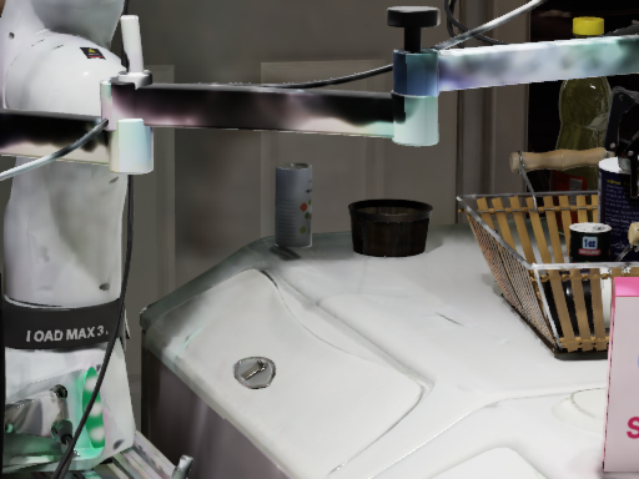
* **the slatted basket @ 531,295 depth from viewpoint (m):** 2.3
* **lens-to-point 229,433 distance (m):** 2.5
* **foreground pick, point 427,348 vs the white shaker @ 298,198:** point 427,348
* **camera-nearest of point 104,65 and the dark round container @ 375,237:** point 104,65
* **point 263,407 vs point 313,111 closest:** point 313,111
